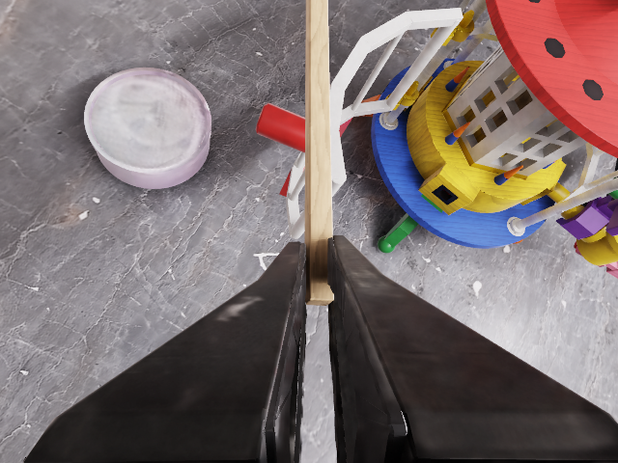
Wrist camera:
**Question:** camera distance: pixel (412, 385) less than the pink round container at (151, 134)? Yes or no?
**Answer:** yes

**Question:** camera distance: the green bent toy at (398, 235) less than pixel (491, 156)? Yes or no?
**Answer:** no

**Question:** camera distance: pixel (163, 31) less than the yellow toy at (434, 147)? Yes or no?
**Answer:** no

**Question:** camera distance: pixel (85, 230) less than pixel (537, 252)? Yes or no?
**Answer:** yes

